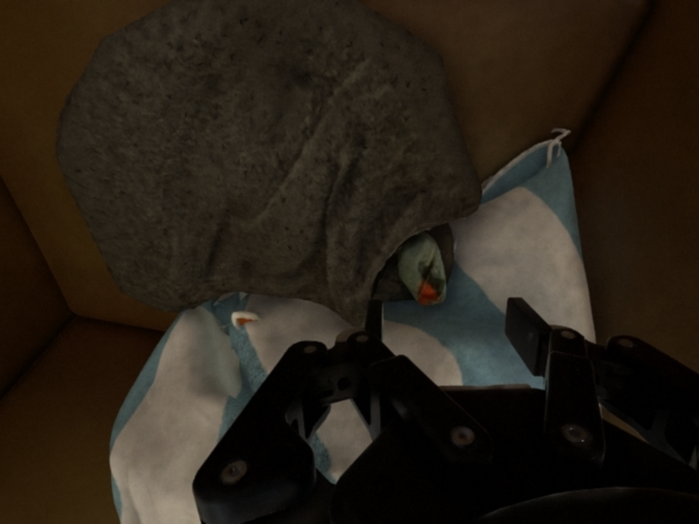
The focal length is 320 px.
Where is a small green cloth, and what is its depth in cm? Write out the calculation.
Location: (420, 273)
Opposite edges: (398, 273), (443, 265)
Size in pixels = √((443 - 398)² + (273 - 265)²) = 46 px
Physical size ≈ 3.8 cm
Depth = focal length × physical size / size in pixels = 320 × 3.8 / 46 = 26.4 cm
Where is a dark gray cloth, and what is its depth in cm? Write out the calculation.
Location: (285, 176)
Opposite edges: (58, 163), (473, 163)
Size in pixels = 473 - 58 = 415 px
Physical size ≈ 29.5 cm
Depth = focal length × physical size / size in pixels = 320 × 29.5 / 415 = 22.7 cm
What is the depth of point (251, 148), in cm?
21.0
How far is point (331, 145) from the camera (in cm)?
21.1
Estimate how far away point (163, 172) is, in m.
0.223
